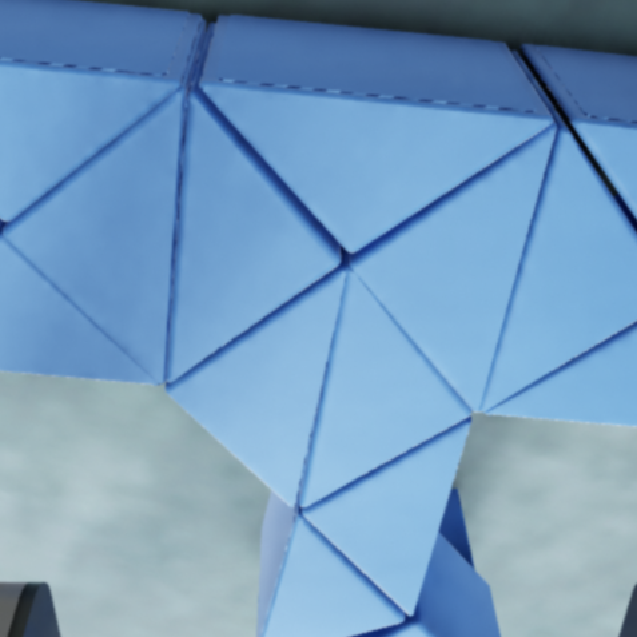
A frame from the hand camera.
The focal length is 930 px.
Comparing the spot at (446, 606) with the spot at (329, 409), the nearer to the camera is the spot at (329, 409).
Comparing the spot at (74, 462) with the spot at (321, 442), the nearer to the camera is the spot at (321, 442).
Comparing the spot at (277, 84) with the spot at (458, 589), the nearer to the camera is the spot at (277, 84).
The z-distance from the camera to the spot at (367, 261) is 8.9 cm.
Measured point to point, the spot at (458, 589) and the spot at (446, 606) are 0.8 cm apart.
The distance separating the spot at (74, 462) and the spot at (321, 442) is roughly 7.4 cm.
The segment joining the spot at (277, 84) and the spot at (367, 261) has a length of 1.9 cm.
